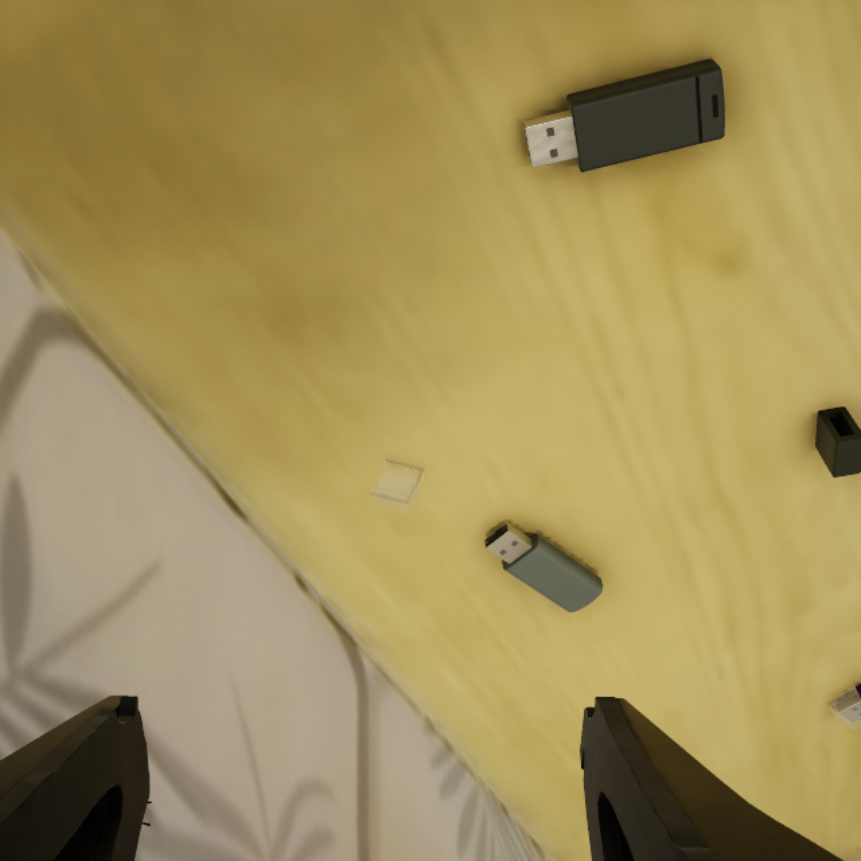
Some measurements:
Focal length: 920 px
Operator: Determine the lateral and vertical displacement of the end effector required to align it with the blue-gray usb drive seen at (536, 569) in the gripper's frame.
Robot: 0.048 meters to the right, 0.096 meters down
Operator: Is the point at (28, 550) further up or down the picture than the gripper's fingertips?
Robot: up
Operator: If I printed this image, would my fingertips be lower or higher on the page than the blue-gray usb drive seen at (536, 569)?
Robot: lower
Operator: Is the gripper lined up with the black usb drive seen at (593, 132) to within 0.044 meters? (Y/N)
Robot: N
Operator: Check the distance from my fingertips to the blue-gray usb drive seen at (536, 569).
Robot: approximately 0.220 meters
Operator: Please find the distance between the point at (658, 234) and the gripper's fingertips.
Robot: approximately 0.190 meters
